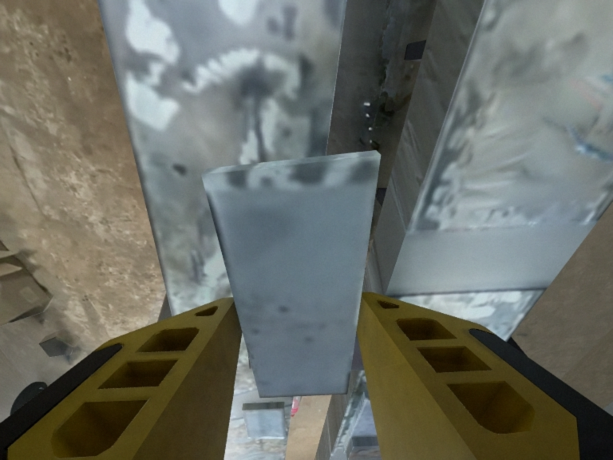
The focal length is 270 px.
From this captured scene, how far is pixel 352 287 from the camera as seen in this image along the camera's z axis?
84 mm

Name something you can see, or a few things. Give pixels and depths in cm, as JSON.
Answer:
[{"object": "small gray plate", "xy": [260, 425], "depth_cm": 21.0}]

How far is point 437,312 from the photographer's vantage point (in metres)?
0.074

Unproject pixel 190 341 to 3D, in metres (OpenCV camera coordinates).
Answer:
(-0.031, 0.030, 0.072)

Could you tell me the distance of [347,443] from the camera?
237 mm

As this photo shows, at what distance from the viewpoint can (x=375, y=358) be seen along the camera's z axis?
2.95 inches

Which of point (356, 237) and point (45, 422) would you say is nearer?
point (45, 422)

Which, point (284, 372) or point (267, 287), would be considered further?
point (284, 372)

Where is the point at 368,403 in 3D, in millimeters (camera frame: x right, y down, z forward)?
(47, 132, 202)

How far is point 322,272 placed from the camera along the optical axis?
80mm

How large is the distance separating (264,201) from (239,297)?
0.114 ft

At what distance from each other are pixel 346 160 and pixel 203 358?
5.6cm

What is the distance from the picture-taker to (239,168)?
0.210ft

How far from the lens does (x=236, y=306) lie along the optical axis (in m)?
0.086

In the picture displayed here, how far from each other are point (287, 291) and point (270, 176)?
0.123 ft

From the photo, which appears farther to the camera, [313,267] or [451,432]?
[313,267]

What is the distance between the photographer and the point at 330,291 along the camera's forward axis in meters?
0.084

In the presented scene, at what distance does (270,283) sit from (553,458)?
0.214 ft
